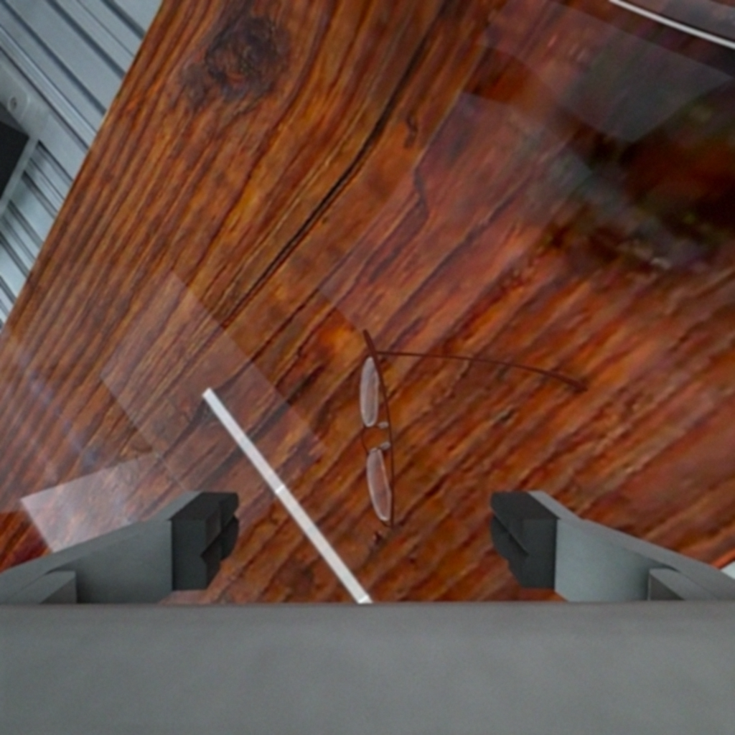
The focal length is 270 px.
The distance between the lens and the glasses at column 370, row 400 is twenty centimetres.
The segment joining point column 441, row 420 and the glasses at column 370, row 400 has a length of five centimetres.
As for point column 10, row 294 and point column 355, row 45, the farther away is point column 10, row 294.
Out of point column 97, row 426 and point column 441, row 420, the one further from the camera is point column 97, row 426.
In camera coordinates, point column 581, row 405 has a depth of seventeen centimetres.
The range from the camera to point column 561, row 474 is eighteen centimetres.
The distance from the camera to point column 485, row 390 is nineteen centimetres.
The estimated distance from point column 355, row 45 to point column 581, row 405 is twenty-nine centimetres.
